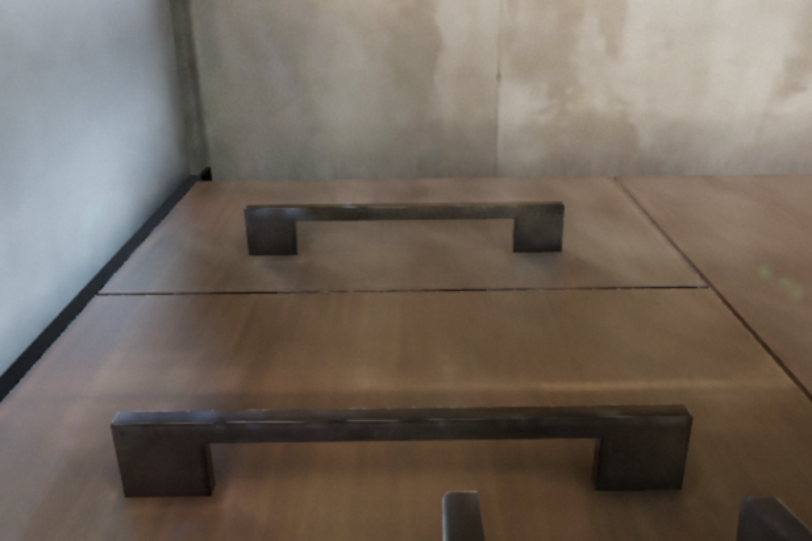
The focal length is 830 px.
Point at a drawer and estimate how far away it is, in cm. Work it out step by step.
Location: (624, 256)
Opposite edges: (146, 238), (660, 231)
Size in pixels = sqrt((660 - 146)**2 + (238 - 231)**2) = 514 px
True size ~ 38.5 cm
Depth = focal length * true size / size in pixels = 830 * 38.5 / 514 = 62.2 cm
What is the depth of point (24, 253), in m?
0.459
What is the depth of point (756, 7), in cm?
79.8
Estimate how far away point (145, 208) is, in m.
0.670
